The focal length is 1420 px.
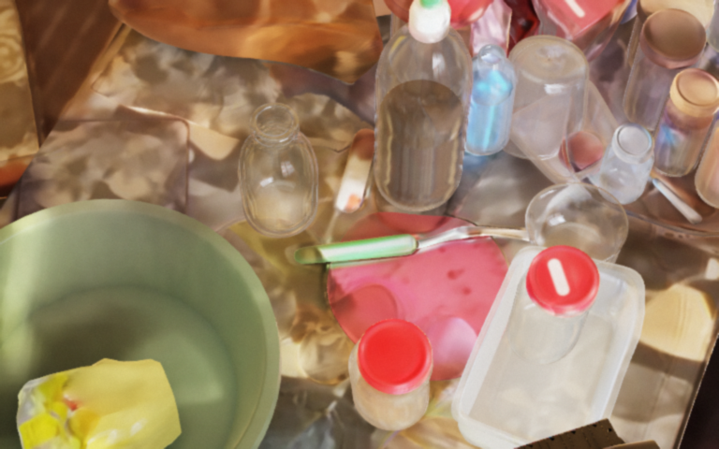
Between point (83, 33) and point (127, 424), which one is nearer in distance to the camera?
point (127, 424)

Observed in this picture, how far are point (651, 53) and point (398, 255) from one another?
28.2 centimetres

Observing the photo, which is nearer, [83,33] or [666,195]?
[666,195]

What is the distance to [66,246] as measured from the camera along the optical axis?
3.914 feet

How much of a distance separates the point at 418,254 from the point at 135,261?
0.25 m

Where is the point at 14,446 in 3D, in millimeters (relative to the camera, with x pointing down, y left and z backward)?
(182, 283, -1159)

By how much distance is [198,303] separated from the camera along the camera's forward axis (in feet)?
3.98

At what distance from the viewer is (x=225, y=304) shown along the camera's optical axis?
3.878 ft

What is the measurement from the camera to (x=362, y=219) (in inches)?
50.06

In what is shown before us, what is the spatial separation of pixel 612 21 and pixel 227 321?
0.45 metres

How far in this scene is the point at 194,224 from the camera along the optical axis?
1169 mm

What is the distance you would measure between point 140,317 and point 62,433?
0.476 feet

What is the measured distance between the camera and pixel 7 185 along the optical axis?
1.59 m

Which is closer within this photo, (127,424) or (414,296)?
(127,424)

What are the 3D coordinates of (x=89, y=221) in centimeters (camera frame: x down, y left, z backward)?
(-0.3, 22.5, -118.1)

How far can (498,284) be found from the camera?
48.83 inches

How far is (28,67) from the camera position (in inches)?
65.29
